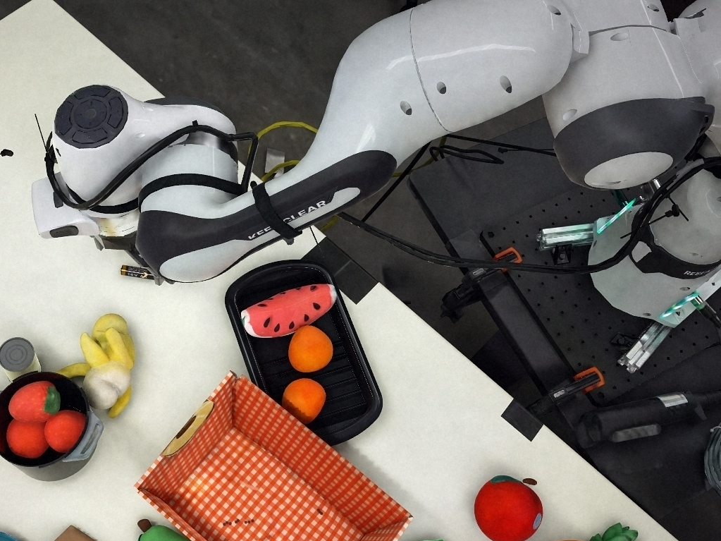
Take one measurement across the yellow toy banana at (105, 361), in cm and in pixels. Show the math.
True size ≈ 7.7 cm
Endpoints: (79, 342), (130, 379)
Size in pixels = sqrt((130 - 79)^2 + (379 - 342)^2) = 63 px
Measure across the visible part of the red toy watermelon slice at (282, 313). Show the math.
True size ≈ 13.1 cm
Endpoints: (243, 327), (336, 296)
Size in pixels = sqrt((336 - 243)^2 + (327 - 296)^2) = 98 px
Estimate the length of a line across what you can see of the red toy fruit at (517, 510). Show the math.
True size ≈ 8.0 cm
Endpoints: (474, 510), (542, 510)
Size in pixels = 542 - 474 = 68 px
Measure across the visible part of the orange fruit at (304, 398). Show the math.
True size ≈ 5.3 cm
Endpoints: (288, 385), (319, 411)
Size in pixels = sqrt((319 - 288)^2 + (411 - 385)^2) = 40 px
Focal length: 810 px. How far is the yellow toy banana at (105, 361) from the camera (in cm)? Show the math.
Distance = focal length * true size / size in pixels = 810 * 7.7 / 63 = 99.0 cm
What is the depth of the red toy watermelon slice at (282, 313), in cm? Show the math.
Distance = focal length * true size / size in pixels = 810 * 13.1 / 98 = 108.3 cm
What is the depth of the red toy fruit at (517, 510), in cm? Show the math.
Distance = focal length * true size / size in pixels = 810 * 8.0 / 68 = 95.3 cm
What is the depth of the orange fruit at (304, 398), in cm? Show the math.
Distance = focal length * true size / size in pixels = 810 * 5.3 / 40 = 107.3 cm
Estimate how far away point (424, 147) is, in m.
1.45
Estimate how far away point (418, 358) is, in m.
1.10
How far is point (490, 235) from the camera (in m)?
1.23
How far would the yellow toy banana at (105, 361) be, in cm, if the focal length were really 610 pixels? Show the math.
Distance = focal length * true size / size in pixels = 610 * 7.7 / 63 = 74.6 cm
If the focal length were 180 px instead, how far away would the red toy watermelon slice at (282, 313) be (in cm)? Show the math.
Distance = focal length * true size / size in pixels = 180 * 13.1 / 98 = 24.1 cm
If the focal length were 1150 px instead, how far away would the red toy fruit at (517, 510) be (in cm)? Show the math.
Distance = focal length * true size / size in pixels = 1150 * 8.0 / 68 = 135.3 cm
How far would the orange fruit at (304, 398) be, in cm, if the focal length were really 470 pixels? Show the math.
Distance = focal length * true size / size in pixels = 470 * 5.3 / 40 = 62.3 cm
